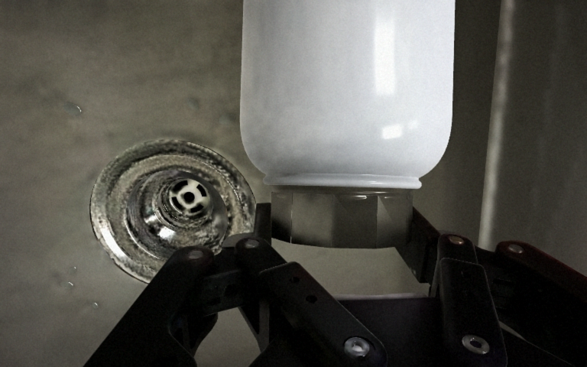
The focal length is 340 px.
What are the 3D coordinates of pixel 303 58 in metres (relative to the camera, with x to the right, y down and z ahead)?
(0.003, -0.041, 0.112)

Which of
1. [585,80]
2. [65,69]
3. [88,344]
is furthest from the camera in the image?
[88,344]

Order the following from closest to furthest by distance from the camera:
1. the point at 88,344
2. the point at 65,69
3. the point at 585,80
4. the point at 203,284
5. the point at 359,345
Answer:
the point at 359,345 < the point at 203,284 < the point at 585,80 < the point at 65,69 < the point at 88,344

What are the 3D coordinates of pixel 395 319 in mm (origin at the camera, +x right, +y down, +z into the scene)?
(26, 35, 88)

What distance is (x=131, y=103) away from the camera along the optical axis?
0.250 m

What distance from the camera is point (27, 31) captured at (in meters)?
0.226

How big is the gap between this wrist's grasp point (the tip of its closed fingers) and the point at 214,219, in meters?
0.178

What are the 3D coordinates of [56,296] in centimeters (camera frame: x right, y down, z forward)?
(-20.4, 9.7, 29.1)

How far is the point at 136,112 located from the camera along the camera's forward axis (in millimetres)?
252

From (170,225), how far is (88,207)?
7.1 cm

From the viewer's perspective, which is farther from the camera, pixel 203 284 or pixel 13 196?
pixel 13 196

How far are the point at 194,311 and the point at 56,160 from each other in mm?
215

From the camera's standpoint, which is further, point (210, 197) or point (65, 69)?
point (210, 197)

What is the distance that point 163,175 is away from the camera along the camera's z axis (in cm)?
30.1

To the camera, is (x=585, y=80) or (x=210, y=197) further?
(x=210, y=197)

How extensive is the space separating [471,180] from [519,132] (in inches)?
2.05

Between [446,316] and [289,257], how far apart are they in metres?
0.228

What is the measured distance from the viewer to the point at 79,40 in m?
0.232

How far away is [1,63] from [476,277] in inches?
11.97

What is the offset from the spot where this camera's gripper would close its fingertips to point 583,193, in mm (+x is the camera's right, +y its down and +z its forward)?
(157, -11, 33)

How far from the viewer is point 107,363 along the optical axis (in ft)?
0.231

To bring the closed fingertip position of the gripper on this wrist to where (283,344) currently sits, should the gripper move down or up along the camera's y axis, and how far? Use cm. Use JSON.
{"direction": "down", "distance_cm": 2.1}

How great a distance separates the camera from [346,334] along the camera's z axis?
0.074m

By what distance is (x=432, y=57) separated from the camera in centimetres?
11.6

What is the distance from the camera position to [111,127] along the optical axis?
0.833 ft

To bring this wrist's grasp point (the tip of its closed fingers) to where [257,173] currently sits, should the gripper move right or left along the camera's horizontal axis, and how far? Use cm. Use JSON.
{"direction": "left", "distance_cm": 4.8}

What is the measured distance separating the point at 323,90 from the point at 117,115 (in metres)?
0.201
